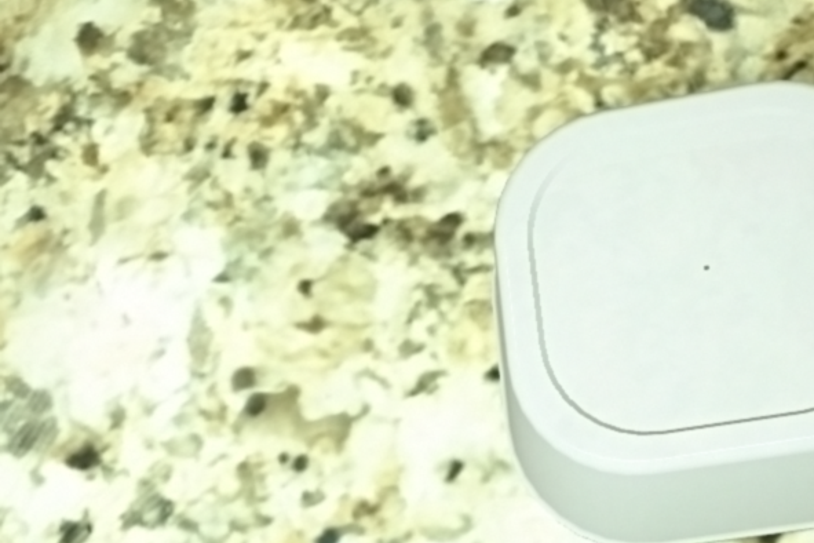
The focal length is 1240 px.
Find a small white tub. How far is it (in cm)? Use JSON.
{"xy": [632, 433], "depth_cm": 20.9}
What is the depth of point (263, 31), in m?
0.299
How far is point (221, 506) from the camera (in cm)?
26.3
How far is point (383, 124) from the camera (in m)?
0.285
